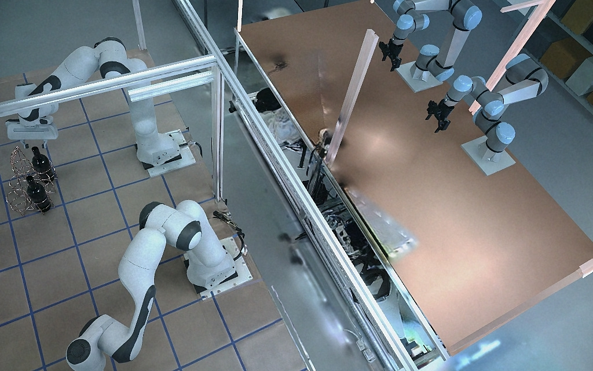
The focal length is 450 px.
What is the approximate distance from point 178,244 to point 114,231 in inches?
34.51

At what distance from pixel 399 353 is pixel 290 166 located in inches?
23.79

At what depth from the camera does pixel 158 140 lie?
2.322m

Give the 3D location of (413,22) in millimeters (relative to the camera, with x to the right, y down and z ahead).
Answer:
(611, -847, 2350)

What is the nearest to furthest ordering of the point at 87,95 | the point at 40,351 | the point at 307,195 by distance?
the point at 307,195
the point at 87,95
the point at 40,351

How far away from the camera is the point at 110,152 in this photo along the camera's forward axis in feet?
7.963

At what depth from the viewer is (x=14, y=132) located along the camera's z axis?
2018 mm

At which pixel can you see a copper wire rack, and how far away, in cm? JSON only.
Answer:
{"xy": [13, 159], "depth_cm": 195.3}

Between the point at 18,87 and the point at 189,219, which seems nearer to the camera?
the point at 189,219

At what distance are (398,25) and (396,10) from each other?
167 millimetres

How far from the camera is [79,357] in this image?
4.356 feet

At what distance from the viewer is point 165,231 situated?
145.4cm

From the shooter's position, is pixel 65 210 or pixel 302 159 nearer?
pixel 65 210

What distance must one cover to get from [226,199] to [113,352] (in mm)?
1060

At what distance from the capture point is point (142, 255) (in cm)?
138.5

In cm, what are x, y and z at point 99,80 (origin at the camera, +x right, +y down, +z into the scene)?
(-63.4, -33.9, 145.4)

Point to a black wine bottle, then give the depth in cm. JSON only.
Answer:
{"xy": [37, 164], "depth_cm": 212.4}

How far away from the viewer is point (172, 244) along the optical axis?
1477mm

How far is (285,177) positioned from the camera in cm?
137.5
